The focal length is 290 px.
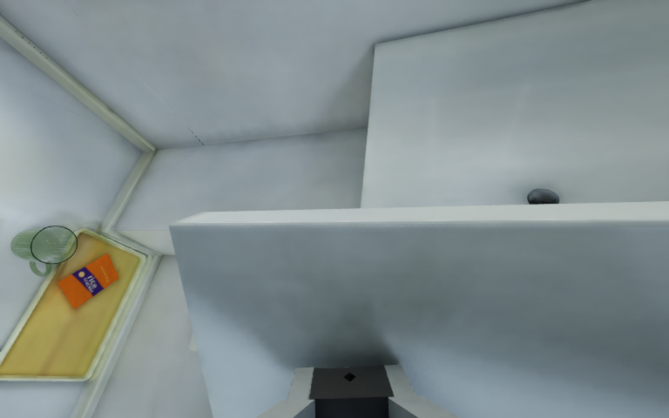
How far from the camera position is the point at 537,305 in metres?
0.066

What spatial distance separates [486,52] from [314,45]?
1.009ft

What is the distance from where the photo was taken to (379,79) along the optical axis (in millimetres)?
486

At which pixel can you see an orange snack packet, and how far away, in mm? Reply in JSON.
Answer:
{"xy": [91, 278], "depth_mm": 761}

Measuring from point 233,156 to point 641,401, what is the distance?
85.3cm

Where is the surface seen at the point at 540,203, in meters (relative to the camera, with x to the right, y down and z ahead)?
(0.211, -0.006, 0.294)

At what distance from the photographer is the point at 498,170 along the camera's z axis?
346mm

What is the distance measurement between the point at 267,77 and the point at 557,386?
27.20 inches

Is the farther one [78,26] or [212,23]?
[78,26]

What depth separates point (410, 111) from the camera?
430mm

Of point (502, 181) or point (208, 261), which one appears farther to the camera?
point (502, 181)

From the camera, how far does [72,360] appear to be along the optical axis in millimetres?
729

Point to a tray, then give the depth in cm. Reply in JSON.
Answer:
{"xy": [49, 331], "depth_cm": 68.5}

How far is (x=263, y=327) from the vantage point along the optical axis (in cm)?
9.1

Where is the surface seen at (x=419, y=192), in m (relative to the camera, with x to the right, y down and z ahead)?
(0.107, -0.020, 0.360)

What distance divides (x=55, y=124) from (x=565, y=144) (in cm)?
104.8

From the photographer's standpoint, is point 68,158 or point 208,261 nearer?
point 208,261

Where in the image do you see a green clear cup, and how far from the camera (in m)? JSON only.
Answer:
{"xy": [42, 245], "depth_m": 0.684}

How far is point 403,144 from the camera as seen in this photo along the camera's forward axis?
40.4 cm

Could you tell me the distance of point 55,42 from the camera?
0.634 meters
